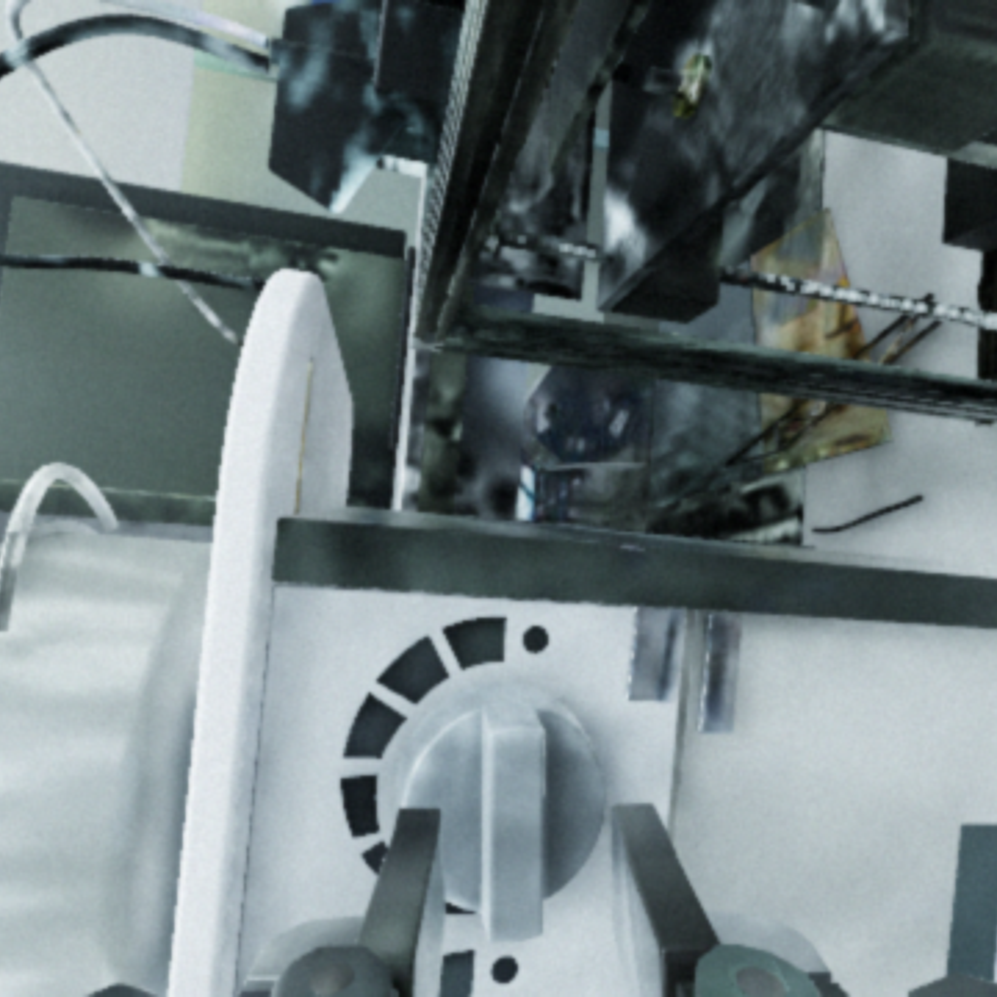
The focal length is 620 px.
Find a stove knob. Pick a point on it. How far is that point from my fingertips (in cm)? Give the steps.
Where the fingertips would meet: pixel (527, 865), depth: about 10.5 cm
Stove knob: pixel (530, 829), depth: about 11.2 cm
Ahead = object depth - fingertip depth = 11.2 - 10.5 = 0.7 cm
Right of the fingertips: about 0.1 cm
Down from the fingertips: about -0.3 cm
Total distance = sqrt(ahead^2 + right^2 + down^2) = sqrt(0.7^2 + 0.1^2 + (-0.3)^2) = 0.8 cm
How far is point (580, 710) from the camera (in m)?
0.137
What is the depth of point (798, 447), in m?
0.746
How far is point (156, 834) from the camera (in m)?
0.118
